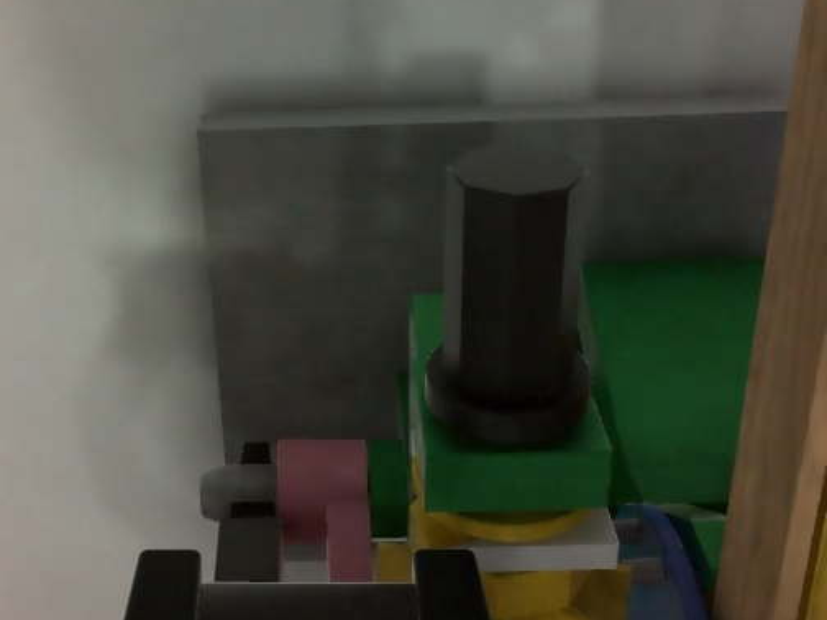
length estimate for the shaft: 38 millimetres
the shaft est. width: 17 millimetres
